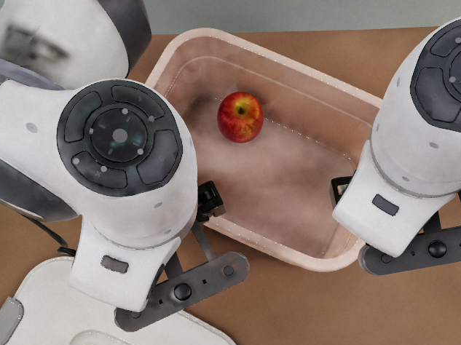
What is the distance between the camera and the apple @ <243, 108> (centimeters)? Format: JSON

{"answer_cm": 84.3}

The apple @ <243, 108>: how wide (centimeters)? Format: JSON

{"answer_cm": 6.5}

